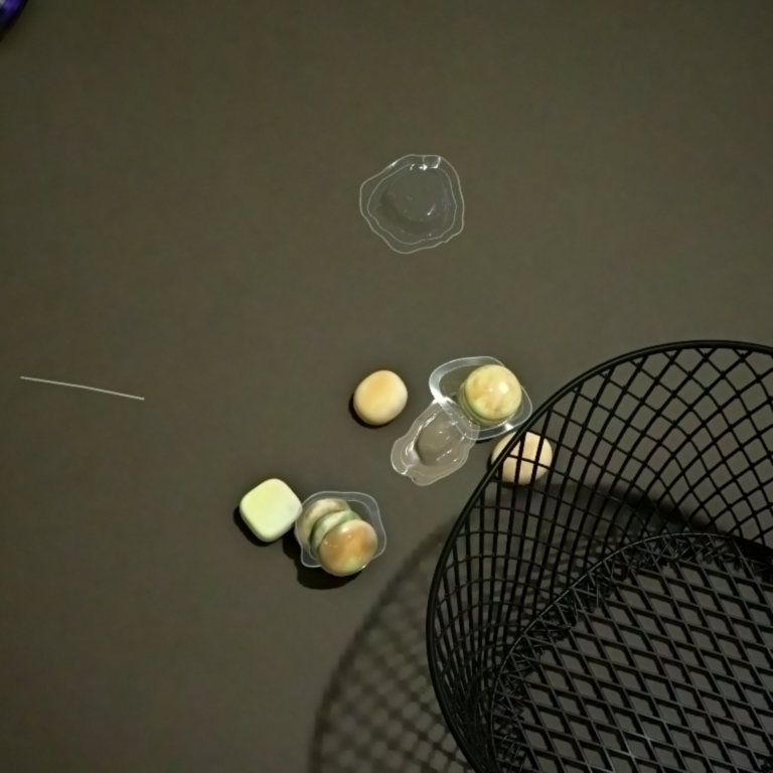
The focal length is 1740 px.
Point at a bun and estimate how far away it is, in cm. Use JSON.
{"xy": [384, 394], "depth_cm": 73.5}
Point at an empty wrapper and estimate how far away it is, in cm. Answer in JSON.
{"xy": [434, 433], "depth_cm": 72.2}
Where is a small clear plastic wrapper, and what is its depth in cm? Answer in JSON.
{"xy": [416, 209], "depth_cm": 77.6}
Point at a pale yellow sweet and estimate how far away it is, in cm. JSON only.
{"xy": [267, 498], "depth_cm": 71.4}
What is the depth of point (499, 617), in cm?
66.4
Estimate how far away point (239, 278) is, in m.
0.780
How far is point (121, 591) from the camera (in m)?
0.707
